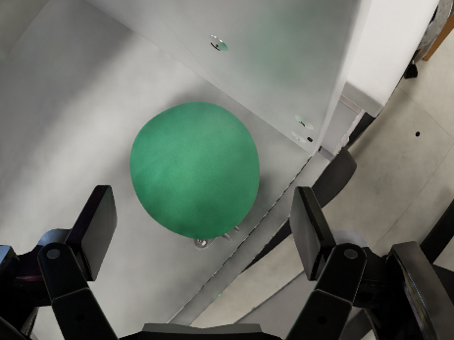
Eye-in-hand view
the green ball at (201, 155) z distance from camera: 12 cm
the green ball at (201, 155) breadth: 6 cm
